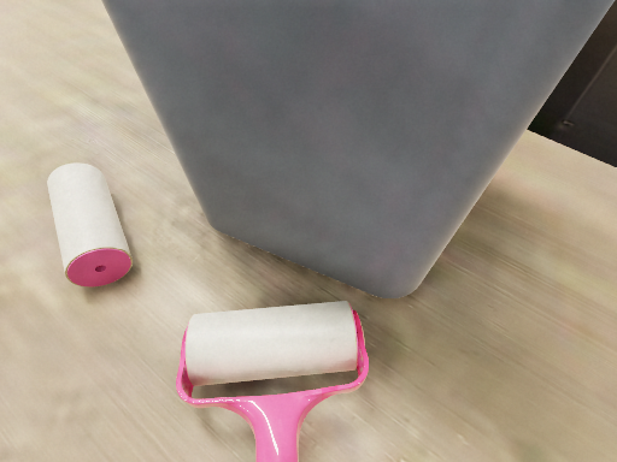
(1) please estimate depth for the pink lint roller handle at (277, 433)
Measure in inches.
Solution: Close to 7 in.
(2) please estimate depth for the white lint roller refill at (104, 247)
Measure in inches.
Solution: Close to 10 in.
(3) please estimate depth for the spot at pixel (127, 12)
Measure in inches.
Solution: Close to 6 in.
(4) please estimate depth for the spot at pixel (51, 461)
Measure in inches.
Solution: Close to 8 in.
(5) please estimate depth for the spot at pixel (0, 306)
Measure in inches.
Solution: Close to 11 in.
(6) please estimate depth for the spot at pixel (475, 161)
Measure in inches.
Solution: Close to 6 in.
